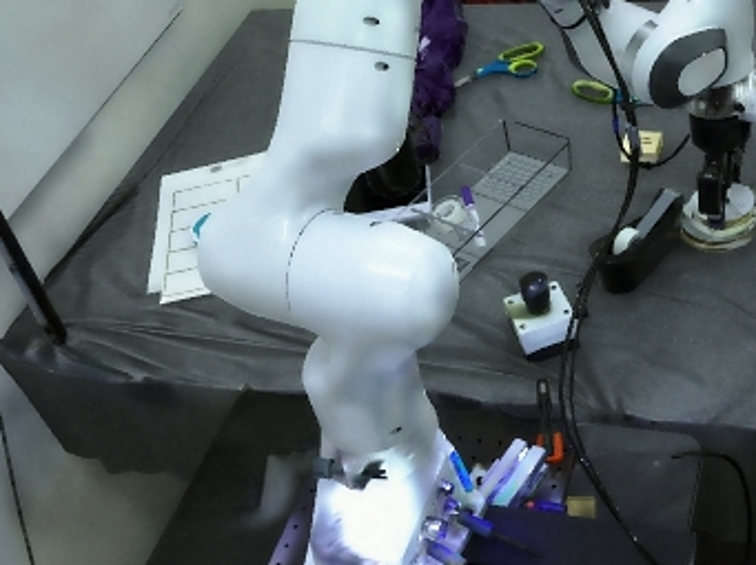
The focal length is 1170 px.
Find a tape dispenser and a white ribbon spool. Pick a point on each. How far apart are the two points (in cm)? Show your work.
Tape dispenser: pixel (659, 222), depth ≈ 154.4 cm
White ribbon spool: pixel (739, 222), depth ≈ 152.3 cm
Offset in the image plane ≈ 9.9 cm
Depth offset = 154.4 - 152.3 = 2.1 cm
Straight-line distance = sqrt(offset in the image plane^2 + depth offset^2) = sqrt(9.9^2 + 2.1^2) = 10.1 cm
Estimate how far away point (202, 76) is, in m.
2.144
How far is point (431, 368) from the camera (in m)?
1.472
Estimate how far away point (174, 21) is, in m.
2.054
